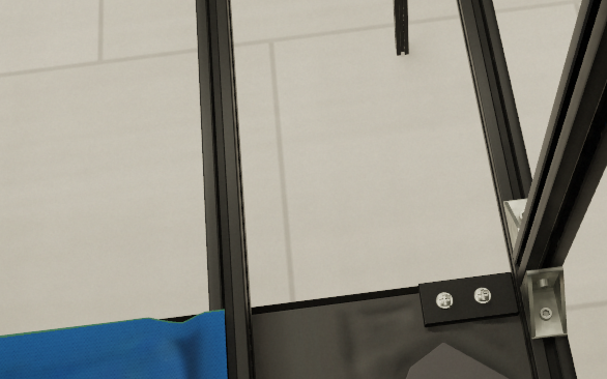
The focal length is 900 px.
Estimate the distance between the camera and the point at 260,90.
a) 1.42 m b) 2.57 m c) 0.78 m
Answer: a)
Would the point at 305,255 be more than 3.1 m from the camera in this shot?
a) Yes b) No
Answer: b)
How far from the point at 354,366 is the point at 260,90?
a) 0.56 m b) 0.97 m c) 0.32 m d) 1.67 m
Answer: b)
